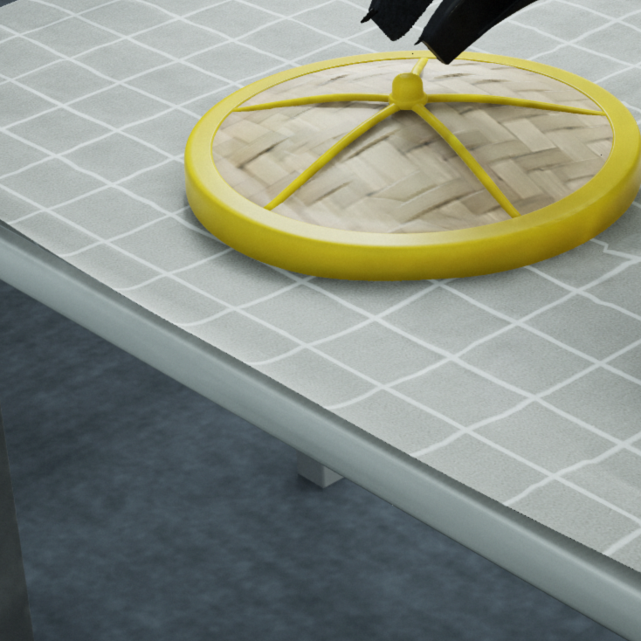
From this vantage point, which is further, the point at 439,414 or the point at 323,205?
the point at 323,205

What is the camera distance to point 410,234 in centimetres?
101.8

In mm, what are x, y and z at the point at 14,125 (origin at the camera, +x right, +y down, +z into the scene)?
(-156, -100, 1185)

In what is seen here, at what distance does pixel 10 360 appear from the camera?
2468mm

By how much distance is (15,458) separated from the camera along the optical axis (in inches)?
90.53

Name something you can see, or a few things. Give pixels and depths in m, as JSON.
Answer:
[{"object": "woven steamer lid", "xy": [443, 200], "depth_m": 1.034}]

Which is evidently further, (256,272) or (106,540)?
(106,540)

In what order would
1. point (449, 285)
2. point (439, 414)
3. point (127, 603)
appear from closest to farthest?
1. point (439, 414)
2. point (449, 285)
3. point (127, 603)

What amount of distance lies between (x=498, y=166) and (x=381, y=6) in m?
0.096

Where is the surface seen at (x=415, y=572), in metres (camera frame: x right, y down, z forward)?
(0.085, 0.227, 2.098)

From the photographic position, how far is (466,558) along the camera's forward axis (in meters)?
2.112

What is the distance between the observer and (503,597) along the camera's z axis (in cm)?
205.8

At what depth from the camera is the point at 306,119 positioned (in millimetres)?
1101

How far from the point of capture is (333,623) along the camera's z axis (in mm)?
2040

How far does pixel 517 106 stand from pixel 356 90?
0.079 metres

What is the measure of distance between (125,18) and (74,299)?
11.72 inches

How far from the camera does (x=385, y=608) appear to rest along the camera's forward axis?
80.89 inches

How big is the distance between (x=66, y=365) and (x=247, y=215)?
56.42 inches
